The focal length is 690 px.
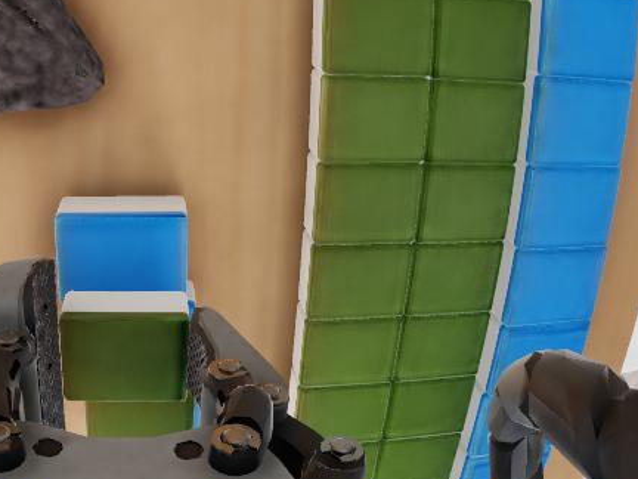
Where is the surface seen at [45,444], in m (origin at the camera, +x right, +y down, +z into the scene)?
(-0.049, 0.039, 0.116)

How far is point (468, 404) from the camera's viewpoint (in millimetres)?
274

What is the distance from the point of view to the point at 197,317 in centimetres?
18.6

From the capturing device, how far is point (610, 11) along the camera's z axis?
0.222 m

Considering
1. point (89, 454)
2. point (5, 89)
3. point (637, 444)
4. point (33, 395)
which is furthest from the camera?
point (5, 89)

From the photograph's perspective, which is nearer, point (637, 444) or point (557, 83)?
point (637, 444)

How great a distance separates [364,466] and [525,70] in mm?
148

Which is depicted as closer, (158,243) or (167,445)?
(167,445)

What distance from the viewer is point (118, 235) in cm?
21.0

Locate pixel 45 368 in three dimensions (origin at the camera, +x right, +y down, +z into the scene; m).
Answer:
(-0.070, 0.035, 0.166)

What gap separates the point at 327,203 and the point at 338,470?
110mm

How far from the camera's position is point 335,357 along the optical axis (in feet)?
0.820

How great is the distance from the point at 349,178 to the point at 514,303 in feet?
0.279

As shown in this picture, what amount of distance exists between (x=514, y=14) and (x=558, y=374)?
195 mm

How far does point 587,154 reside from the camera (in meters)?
0.240

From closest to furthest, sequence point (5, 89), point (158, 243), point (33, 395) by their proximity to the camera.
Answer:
1. point (33, 395)
2. point (5, 89)
3. point (158, 243)

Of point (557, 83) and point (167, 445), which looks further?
point (557, 83)

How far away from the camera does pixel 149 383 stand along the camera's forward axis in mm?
190

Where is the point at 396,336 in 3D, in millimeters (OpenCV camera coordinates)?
(29, 35, 252)

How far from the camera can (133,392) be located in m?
0.190

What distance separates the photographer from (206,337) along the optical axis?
17.7 centimetres

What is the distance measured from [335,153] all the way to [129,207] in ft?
0.228

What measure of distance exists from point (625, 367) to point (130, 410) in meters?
0.814
